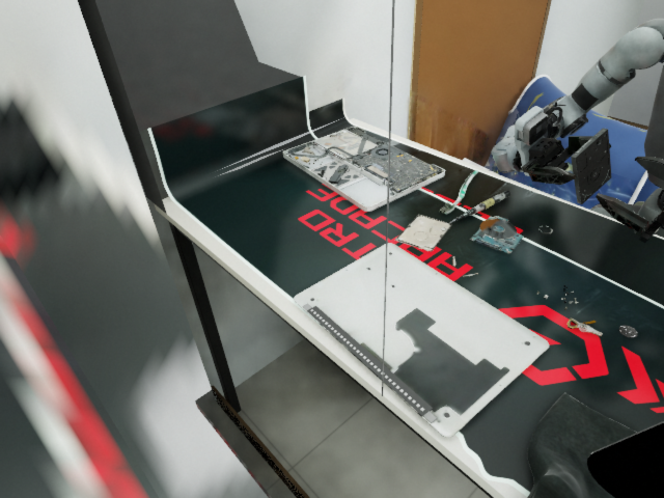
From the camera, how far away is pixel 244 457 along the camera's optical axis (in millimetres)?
1360

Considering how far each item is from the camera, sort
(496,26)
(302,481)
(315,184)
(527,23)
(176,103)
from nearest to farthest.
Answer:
(176,103) < (315,184) < (302,481) < (496,26) < (527,23)

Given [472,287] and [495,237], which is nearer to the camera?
[472,287]

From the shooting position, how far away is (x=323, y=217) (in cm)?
93.7

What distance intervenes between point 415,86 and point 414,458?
3.674 feet

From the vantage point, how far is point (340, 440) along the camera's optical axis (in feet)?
4.545

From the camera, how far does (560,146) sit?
2.568ft

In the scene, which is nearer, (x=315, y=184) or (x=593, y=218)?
(x=593, y=218)

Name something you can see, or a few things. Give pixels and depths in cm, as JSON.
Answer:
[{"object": "silver hard drive case", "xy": [417, 233], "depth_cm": 87.6}, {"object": "silver laptop bottom cover", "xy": [451, 342], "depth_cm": 67.0}, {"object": "blue drive circuit board", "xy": [478, 233], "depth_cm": 86.4}, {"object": "black hard drive", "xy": [586, 163], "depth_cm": 70.3}, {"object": "opened laptop chassis", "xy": [374, 181], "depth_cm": 102.4}]

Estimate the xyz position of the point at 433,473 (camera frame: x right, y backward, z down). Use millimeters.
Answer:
(278, -1296, 618)

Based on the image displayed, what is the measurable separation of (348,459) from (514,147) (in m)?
0.968

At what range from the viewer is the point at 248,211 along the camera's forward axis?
38.12 inches

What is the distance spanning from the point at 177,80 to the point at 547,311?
80.0 cm

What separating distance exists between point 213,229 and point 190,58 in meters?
0.347

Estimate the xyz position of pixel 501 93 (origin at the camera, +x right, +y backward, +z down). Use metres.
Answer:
(0.679, -1.884, -0.621)

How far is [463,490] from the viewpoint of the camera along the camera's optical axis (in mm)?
1257

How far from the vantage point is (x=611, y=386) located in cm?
60.4

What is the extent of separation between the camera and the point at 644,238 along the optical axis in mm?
645
